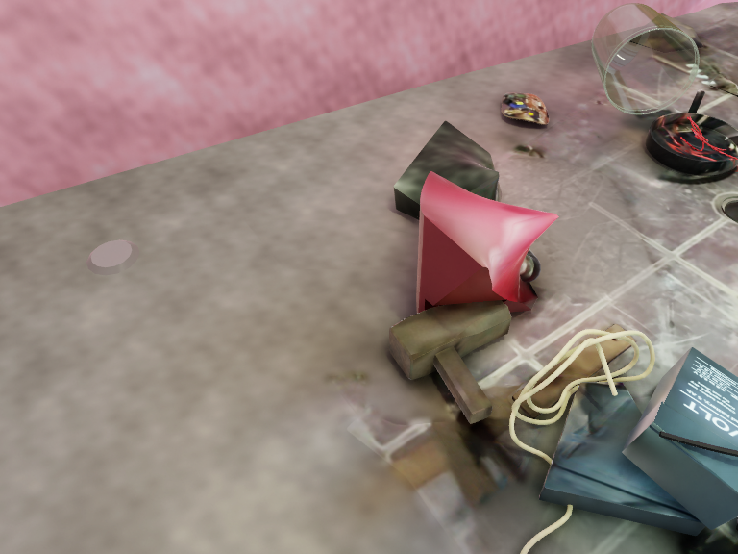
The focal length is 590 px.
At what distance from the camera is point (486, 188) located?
0.594 m

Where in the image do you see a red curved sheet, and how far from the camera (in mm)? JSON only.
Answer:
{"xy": [455, 267], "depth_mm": 432}

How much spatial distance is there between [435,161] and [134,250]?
0.323 meters

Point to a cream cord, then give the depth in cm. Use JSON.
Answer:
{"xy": [572, 354], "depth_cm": 40.3}

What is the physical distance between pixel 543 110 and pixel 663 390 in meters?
0.443

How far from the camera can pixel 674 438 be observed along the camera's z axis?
1.139 feet

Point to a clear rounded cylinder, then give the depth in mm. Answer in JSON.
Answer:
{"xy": [620, 46], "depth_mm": 701}

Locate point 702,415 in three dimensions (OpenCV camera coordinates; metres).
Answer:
(0.207, 0.086, 0.369)

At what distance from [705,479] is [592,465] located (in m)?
0.073

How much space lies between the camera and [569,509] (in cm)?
40.0

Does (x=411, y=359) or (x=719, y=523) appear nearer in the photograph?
(x=719, y=523)

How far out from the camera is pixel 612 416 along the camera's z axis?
431 millimetres

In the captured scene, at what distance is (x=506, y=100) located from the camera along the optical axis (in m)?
0.764

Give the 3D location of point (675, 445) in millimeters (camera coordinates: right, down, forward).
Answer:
(181, 100, 352)

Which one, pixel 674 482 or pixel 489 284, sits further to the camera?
pixel 489 284

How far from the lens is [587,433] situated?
422 mm

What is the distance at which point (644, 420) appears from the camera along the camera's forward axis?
1.264 ft

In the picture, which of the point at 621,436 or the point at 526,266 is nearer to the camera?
the point at 621,436

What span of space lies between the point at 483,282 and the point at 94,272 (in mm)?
374

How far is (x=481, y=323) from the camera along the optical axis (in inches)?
18.88
